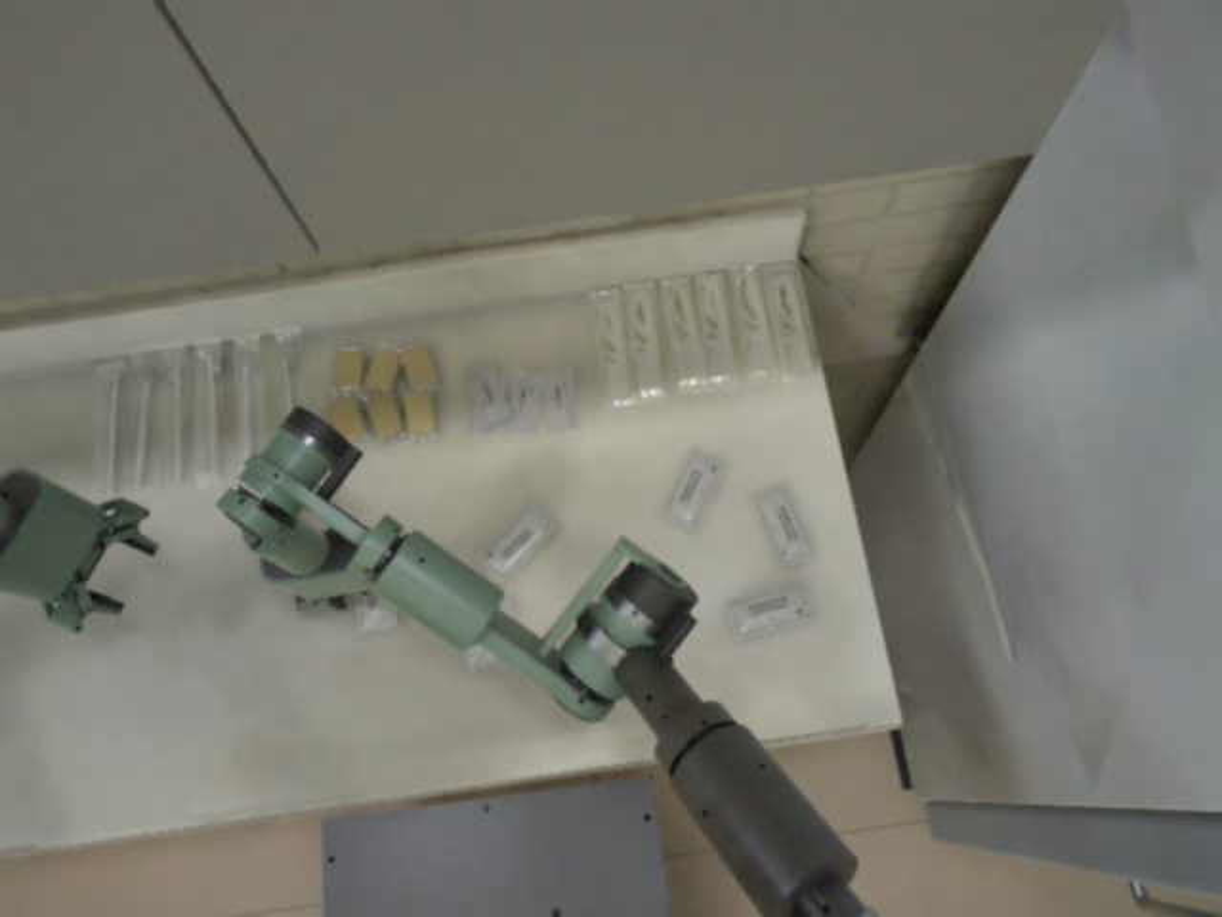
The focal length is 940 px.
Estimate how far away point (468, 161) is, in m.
0.472
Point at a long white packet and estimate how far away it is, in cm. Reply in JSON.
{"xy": [615, 327], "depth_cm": 119.6}
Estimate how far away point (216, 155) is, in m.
0.444
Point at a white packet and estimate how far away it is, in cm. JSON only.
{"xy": [493, 392], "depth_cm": 117.4}
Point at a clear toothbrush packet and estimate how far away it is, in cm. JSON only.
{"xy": [146, 490], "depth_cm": 115.7}
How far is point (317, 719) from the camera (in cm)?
105.9
